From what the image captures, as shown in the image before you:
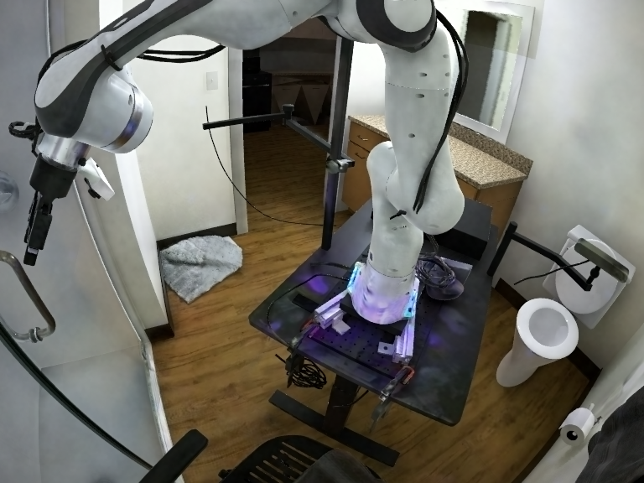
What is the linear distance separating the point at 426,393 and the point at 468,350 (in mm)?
191

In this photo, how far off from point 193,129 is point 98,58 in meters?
1.710

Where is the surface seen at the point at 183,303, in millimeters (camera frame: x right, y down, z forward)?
(-842, 374, 1751)

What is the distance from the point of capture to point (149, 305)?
1.363m

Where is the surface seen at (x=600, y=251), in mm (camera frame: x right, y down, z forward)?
(706, 27, 572)

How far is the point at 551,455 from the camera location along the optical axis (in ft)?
2.821

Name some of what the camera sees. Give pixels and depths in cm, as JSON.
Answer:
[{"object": "black chair", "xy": [244, 472], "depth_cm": 65.9}, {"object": "toilet roll", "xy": [586, 420], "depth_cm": 68.6}, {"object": "bath mat", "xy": [184, 267], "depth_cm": 200.0}, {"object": "coil", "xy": [427, 283], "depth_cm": 83.9}]

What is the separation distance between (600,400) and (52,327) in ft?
6.233

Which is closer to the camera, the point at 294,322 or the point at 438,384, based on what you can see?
the point at 438,384

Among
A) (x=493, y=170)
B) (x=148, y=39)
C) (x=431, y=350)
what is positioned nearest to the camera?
(x=148, y=39)

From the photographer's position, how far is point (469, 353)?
29.08 inches

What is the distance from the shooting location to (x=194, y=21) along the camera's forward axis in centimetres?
25.7

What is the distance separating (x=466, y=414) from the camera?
1276 mm

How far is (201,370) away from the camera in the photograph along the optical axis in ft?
4.612

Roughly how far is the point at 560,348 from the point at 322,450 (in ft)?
3.884

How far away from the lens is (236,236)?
2.342 m

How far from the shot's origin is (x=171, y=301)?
5.738 ft

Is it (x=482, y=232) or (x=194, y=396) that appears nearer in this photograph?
(x=482, y=232)
